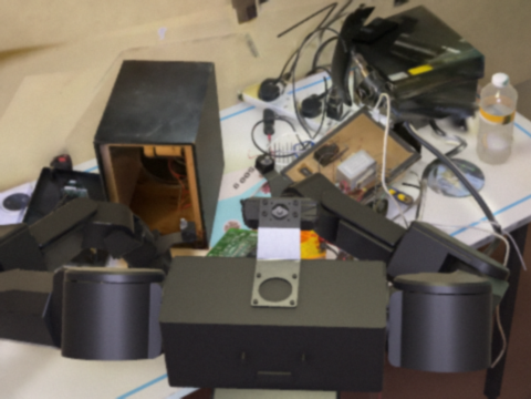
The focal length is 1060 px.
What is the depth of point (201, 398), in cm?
276.5
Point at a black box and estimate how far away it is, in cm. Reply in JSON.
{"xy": [420, 54], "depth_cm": 226.9}
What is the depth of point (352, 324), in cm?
120.7
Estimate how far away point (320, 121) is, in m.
2.313
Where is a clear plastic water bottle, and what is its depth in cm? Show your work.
Position in the image: (496, 102)
Endpoints: (479, 121), (514, 124)
Size in the image = sqrt((514 - 479)**2 + (124 - 121)**2) = 35 px
Actual size ~ 7.2 cm
Depth = focal length * actual size / size in the image = 1060 * 7.2 / 35 = 218.1 cm
